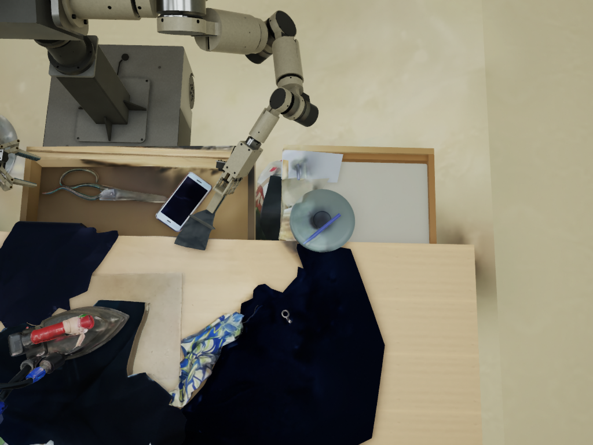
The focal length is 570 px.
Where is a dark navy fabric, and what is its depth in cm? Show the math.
Pixel: (51, 259)
Endpoints: (59, 222), (59, 308)
Size in pixels = 308 − 222 = 86 px
Actual size ≈ 22.3 cm
Depth = focal length × actual size ÷ size in pixels = 570 × 22.3 ÷ 86 = 147.8 cm
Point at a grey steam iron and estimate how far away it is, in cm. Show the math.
Pixel: (56, 329)
Endpoints: (58, 314), (81, 356)
Size in pixels = √((81 − 58)² + (356 − 314)²) = 48 px
Actual size ≈ 11.7 cm
Depth = focal length × actual size ÷ size in pixels = 570 × 11.7 ÷ 48 = 138.9 cm
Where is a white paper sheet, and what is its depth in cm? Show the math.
Pixel: (313, 167)
Endpoints: (310, 178), (312, 151)
Size in pixels = √((312 − 310)² + (178 − 151)²) = 27 px
Actual size ≈ 7.7 cm
Depth = focal length × actual size ÷ size in pixels = 570 × 7.7 ÷ 27 = 162.6 cm
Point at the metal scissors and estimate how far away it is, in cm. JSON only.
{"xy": [119, 195], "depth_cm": 157.7}
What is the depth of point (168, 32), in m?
1.263
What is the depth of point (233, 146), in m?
1.558
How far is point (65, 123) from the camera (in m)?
2.113
